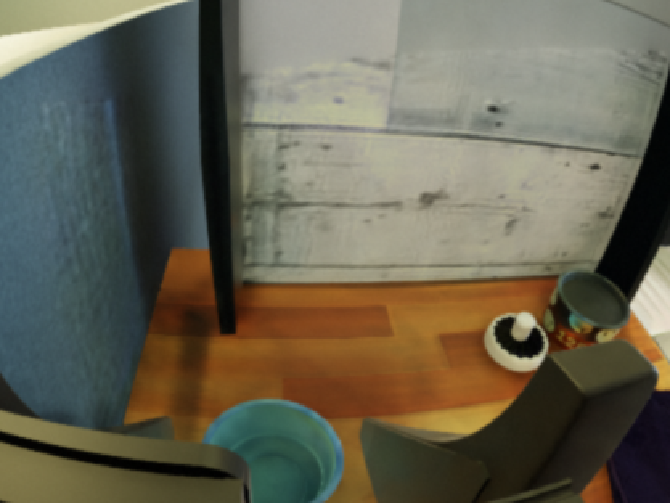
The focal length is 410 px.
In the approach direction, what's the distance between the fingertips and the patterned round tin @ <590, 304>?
8.4 centimeters.
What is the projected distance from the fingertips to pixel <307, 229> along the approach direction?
14.4 centimeters.
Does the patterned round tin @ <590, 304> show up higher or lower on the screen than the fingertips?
Higher.
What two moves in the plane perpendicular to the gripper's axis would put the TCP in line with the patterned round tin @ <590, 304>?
23.0 centimeters right and 1.8 centimeters down.
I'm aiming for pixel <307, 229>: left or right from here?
Right.
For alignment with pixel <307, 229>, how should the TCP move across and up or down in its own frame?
2.7 centimeters right and 2.3 centimeters up.
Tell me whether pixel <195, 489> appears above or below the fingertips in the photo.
Below.
